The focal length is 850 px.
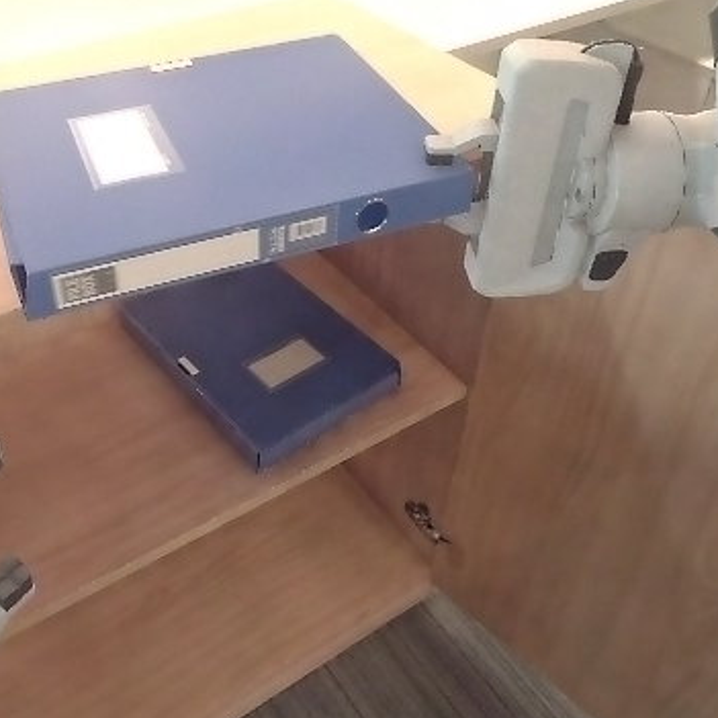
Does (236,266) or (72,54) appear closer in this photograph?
(236,266)

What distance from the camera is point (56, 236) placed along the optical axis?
50.3cm

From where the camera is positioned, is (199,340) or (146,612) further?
(146,612)

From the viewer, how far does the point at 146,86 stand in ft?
2.089

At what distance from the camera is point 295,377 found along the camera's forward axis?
42.31 inches

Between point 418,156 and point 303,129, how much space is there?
0.087 meters

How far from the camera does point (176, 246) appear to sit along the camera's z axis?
1.685 feet

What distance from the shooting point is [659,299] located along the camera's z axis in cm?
87.7

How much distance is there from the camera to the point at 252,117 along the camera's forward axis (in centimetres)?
61.4

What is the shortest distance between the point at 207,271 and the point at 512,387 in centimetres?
61.6

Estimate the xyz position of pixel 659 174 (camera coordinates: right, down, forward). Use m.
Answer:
(0.199, -0.126, 0.582)

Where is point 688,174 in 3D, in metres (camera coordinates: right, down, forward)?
(0.218, -0.127, 0.585)

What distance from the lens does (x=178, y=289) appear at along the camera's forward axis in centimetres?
117.4

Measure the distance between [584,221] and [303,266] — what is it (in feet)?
2.349

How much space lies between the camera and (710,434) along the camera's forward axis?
92.6cm

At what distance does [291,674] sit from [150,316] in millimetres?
578
